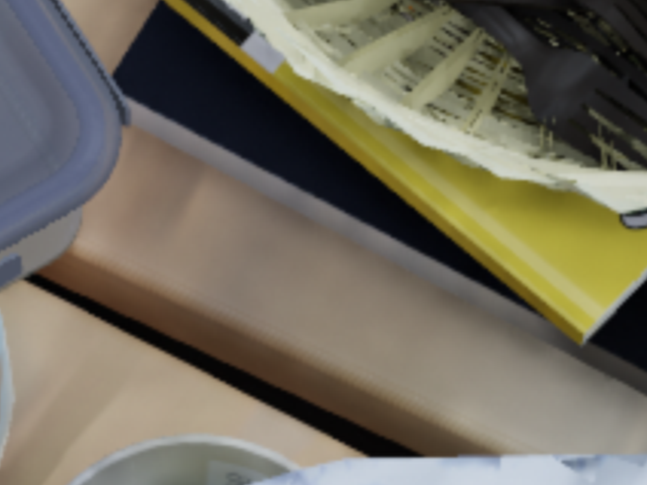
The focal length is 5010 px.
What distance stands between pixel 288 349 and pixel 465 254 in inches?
2.48

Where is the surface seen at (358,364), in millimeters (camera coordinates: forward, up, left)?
(1551, -38, -11)

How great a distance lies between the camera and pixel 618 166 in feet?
4.826

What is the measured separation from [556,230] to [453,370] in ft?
0.257

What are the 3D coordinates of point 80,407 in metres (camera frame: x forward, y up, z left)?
(1.544, -0.051, 0.075)

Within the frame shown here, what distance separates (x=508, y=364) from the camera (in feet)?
5.093

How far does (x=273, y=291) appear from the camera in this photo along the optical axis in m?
1.560

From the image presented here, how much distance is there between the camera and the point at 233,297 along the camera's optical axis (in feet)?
5.114

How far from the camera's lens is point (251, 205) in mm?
1571

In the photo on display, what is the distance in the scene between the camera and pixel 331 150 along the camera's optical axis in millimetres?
1556

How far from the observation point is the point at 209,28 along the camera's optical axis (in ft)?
4.987

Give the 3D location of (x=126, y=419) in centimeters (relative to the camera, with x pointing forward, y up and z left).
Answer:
(154.3, -5.4, 6.1)

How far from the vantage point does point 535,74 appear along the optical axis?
4.868 feet

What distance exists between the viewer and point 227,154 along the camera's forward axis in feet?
5.112
